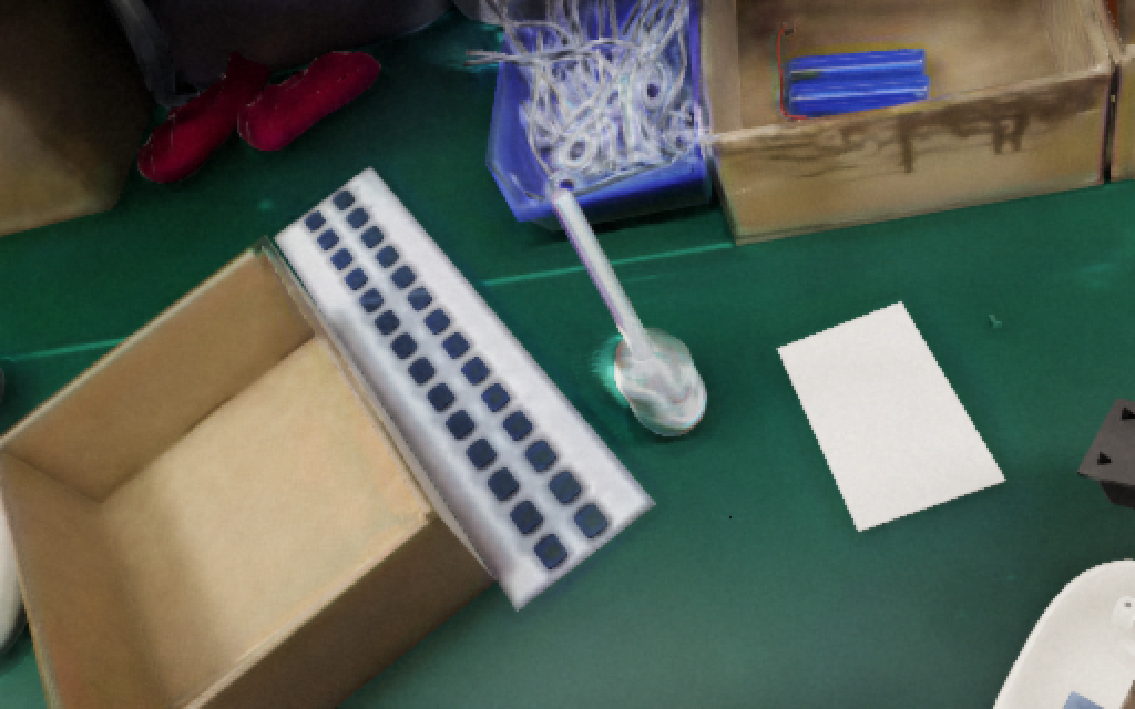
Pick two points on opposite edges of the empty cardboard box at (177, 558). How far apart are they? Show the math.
True size ~ 18.3 cm
Endpoints: (37, 660), (385, 409)
Size in pixels = sqrt((385 - 37)**2 + (660 - 409)**2) = 429 px
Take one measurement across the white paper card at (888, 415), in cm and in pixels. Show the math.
True size ~ 6.1 cm
Endpoints: (820, 446), (952, 387)
Size in pixels = sqrt((952 - 820)**2 + (446 - 387)**2) = 145 px
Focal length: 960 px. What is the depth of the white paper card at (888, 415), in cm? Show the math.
Distance = focal length * true size / size in pixels = 960 * 6.1 / 145 = 40.4 cm
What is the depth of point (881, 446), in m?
0.405
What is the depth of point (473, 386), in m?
0.498
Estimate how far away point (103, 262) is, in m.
0.668
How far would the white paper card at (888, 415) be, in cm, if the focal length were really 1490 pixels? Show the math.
Distance = focal length * true size / size in pixels = 1490 * 6.1 / 145 = 62.7 cm
